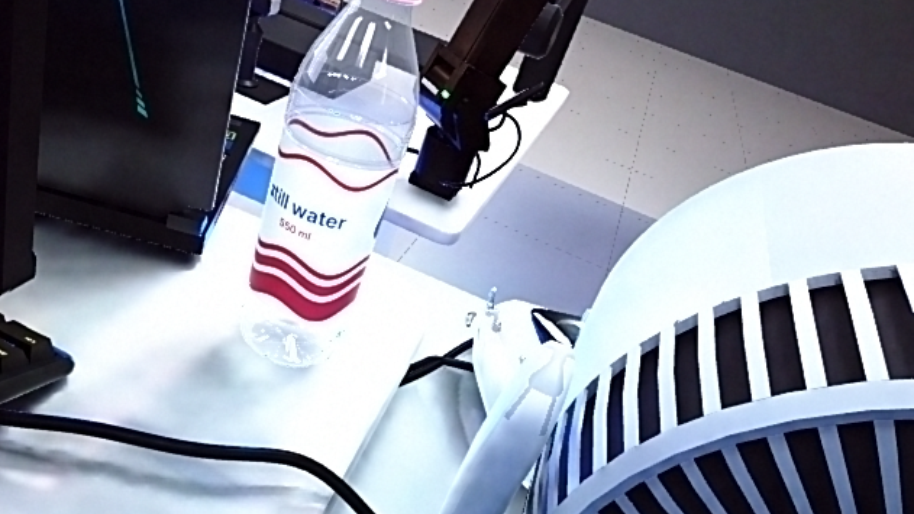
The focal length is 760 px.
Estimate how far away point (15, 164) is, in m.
0.197
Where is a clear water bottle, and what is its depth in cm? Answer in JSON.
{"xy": [315, 220], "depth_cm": 38.4}
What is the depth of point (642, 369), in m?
0.199
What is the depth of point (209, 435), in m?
0.384
